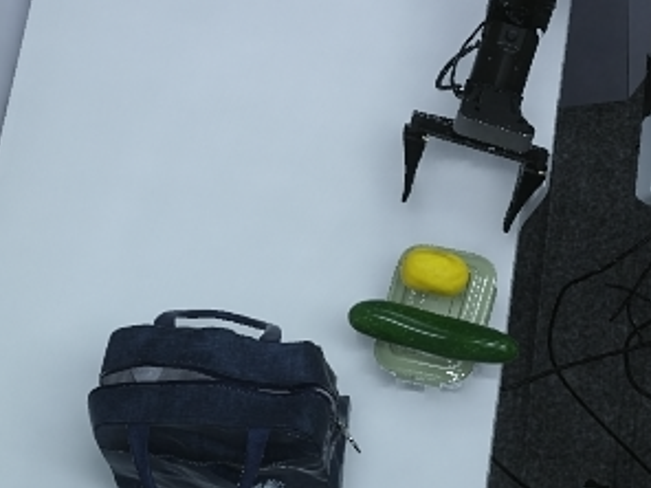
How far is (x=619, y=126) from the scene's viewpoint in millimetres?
3389

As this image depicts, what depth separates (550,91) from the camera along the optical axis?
8.628 feet

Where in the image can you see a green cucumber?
(394, 330)

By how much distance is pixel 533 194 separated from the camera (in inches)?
101.55

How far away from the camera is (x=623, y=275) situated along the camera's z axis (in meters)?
3.292

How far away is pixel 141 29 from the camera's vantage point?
272.2 centimetres

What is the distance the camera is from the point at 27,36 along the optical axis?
107.68 inches

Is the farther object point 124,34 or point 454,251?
point 124,34

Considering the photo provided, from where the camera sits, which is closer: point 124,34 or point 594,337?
point 124,34

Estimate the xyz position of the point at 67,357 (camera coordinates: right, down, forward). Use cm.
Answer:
(-27.1, 11.9, 256.0)

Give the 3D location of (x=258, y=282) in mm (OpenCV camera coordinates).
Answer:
(-71, 40, 2572)

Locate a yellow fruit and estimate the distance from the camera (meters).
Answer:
(445,278), 2.439 meters

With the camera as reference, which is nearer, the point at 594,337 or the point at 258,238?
the point at 258,238

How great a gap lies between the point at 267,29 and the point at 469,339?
48.9 cm

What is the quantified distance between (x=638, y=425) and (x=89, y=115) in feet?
3.035

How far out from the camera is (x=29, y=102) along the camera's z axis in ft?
8.852

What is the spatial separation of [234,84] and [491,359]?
1.554ft

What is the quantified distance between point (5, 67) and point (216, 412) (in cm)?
58.8

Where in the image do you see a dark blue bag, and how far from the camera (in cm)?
(280,401), 232.2 cm

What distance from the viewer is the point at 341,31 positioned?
269.1 cm
